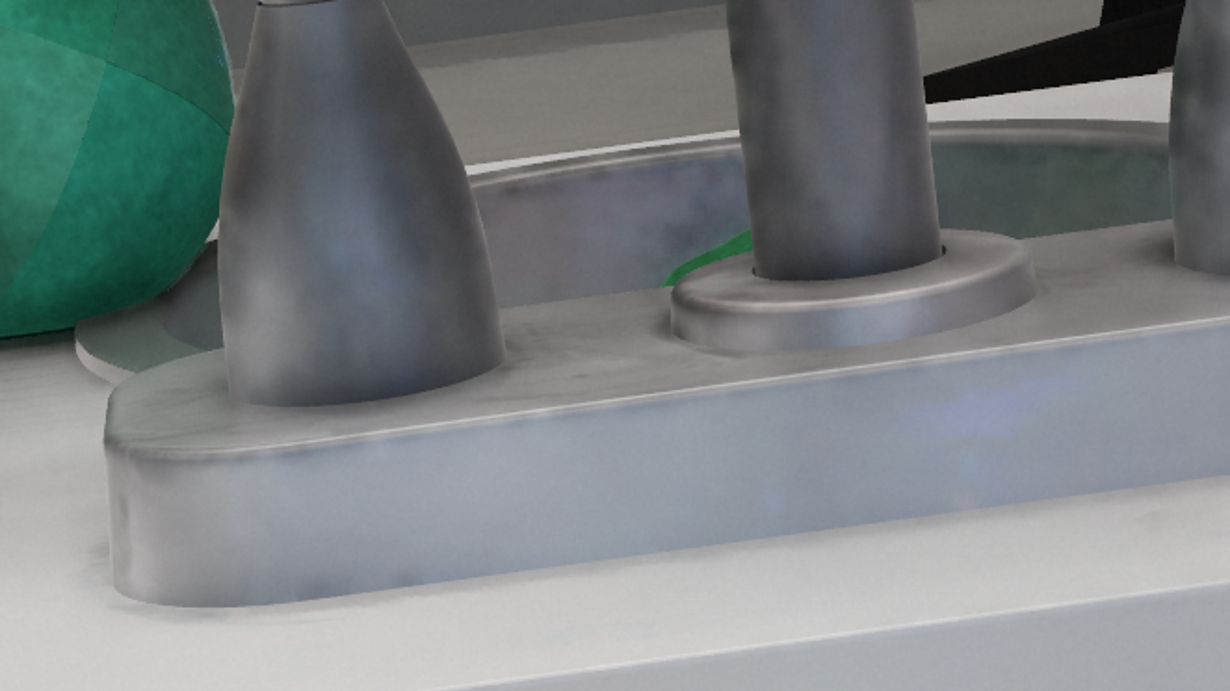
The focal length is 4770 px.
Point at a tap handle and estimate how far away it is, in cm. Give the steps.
Position in the image: (316, 259)
Edges: (224, 155), (451, 132)
Span in pixels = √((451 - 224)² + (155 - 132)²) = 228 px
True span ≈ 2.3 cm
Depth = focal length × true span / span in pixels = 4770 × 2.3 / 228 = 48.1 cm
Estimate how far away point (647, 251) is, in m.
0.692
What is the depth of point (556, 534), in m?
0.470
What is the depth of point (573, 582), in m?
0.463
